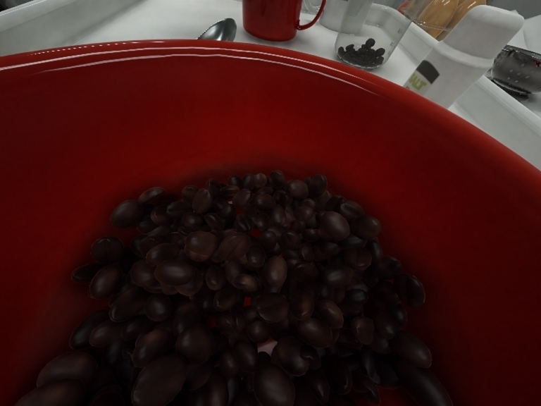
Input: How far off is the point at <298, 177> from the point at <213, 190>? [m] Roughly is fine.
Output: 0.05
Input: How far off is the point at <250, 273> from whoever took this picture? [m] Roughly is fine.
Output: 0.07
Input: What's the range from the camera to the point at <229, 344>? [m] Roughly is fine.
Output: 0.06
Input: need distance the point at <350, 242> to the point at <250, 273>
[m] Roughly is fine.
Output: 0.04
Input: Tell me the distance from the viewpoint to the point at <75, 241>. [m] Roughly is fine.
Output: 0.06
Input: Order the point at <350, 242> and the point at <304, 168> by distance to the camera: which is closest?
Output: point at <350, 242>
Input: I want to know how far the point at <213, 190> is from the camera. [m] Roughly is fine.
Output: 0.07
